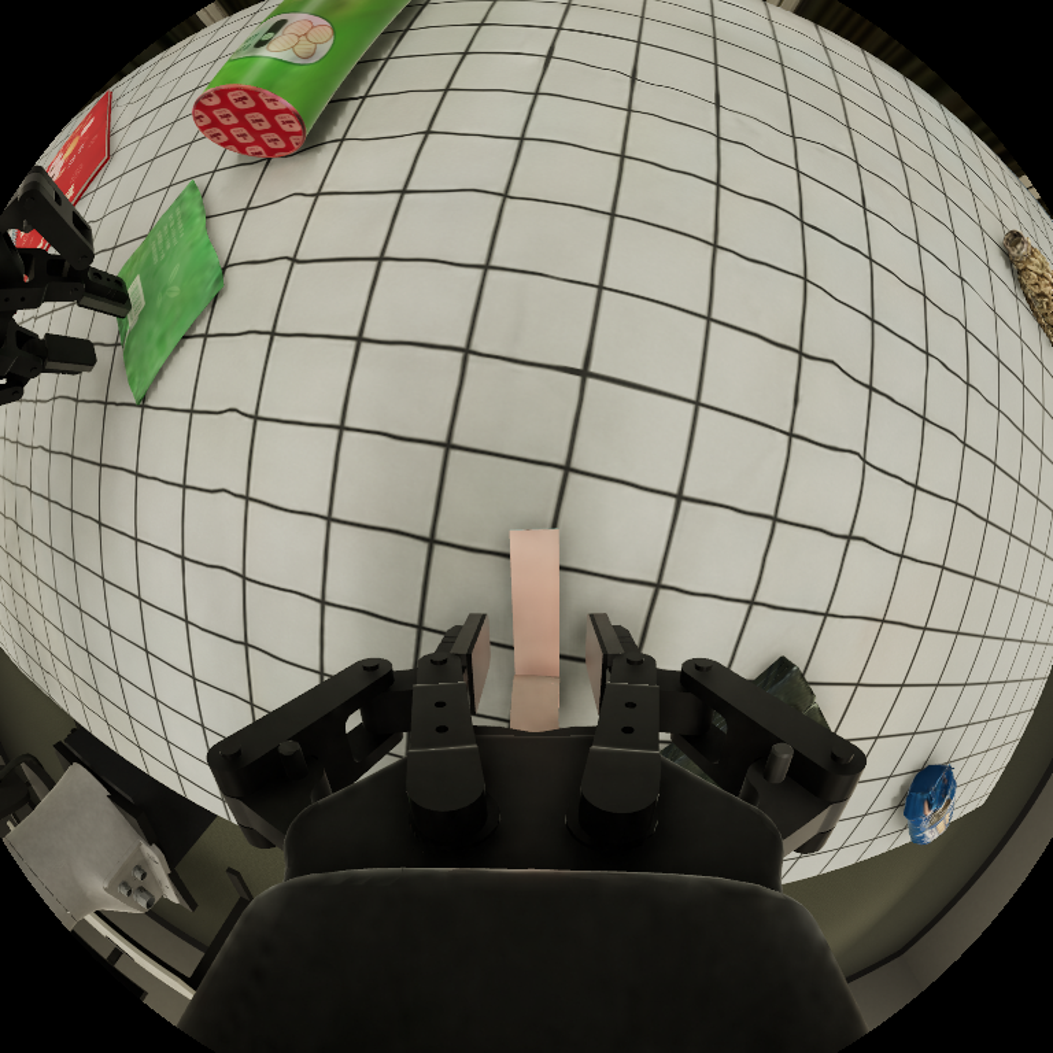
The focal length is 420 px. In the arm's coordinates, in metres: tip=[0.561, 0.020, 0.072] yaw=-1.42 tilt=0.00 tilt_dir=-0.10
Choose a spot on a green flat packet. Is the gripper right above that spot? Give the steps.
Green flat packet: at (173, 276)
Going straight down, the gripper lands at: (538, 627)
Gap right in the image ≈ -0.193 m
Gap up in the image ≈ 0.179 m
Image right, in the arm's axes = (cos(yaw), sin(yaw)) = (cos(-1.42), sin(-1.42)) = (0.150, -0.989)
Image up, in the arm's axes = (-sin(yaw), cos(yaw)) = (0.989, 0.150)
Move = gap right × image right + gap up × image up = -0.193 × (0.150, -0.989) + 0.179 × (0.989, 0.150) = (0.148, 0.218) m
Goal = tip + move = (0.561, 0.020) + (0.148, 0.218) = (0.709, 0.238) m
Distance to move = √(0.148² + 0.218²) = 0.263 m
Lined up (within 0.02 m)? 0.263 ≥ 0.02, so no
